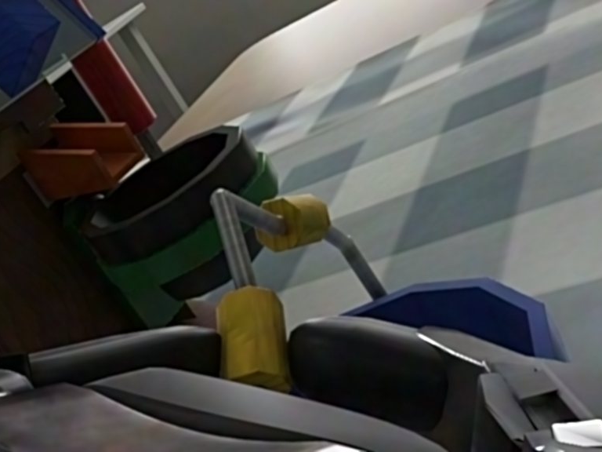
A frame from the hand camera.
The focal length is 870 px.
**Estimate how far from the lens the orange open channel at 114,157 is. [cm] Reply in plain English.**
The orange open channel at 114,157 sits about 30.9 centimeters away.

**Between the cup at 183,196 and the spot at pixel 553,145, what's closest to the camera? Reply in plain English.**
The nearer one is the cup at 183,196.

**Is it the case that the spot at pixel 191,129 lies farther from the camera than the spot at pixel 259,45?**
no

